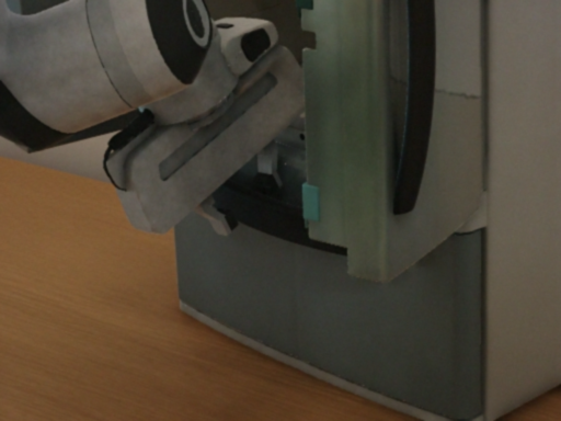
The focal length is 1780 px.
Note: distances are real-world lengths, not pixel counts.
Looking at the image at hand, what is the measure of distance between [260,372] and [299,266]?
0.11m

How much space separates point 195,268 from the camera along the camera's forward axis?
1.70m

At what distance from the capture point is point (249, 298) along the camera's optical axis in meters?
1.65

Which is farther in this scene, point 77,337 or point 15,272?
point 15,272

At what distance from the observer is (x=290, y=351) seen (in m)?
1.62

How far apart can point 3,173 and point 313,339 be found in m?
0.66

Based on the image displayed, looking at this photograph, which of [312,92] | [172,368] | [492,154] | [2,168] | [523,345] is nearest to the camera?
[312,92]

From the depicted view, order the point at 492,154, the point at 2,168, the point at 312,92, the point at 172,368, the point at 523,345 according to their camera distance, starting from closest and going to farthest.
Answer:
1. the point at 312,92
2. the point at 492,154
3. the point at 523,345
4. the point at 172,368
5. the point at 2,168

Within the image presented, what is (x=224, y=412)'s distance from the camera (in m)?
1.55

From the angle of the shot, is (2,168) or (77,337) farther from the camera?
(2,168)

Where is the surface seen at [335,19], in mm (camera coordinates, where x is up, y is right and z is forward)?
(134, 39, 1253)

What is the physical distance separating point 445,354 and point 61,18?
1.396ft

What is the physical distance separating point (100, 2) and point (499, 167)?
0.35 meters

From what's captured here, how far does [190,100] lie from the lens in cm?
144.7

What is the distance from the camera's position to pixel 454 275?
1452mm

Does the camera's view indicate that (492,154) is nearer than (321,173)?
No

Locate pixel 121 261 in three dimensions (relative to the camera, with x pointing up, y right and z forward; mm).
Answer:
(-53, -167, 1870)

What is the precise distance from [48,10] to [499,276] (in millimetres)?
428

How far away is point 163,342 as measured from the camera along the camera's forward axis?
168.8cm

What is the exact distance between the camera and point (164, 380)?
5.297 ft

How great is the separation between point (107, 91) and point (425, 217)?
0.26 metres

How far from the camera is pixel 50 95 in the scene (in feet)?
4.40

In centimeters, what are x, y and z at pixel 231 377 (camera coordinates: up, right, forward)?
(-15.1, -4.4, 161.6)
